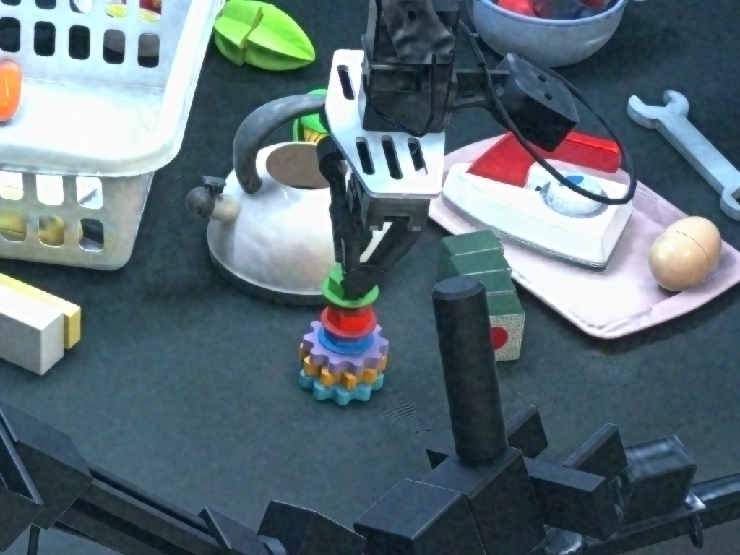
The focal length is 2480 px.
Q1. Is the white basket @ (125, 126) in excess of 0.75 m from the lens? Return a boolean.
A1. true

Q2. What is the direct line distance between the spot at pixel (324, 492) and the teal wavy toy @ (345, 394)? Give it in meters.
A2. Roughly 0.08 m.

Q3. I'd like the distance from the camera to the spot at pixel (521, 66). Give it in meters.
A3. Maybe 1.44 m.

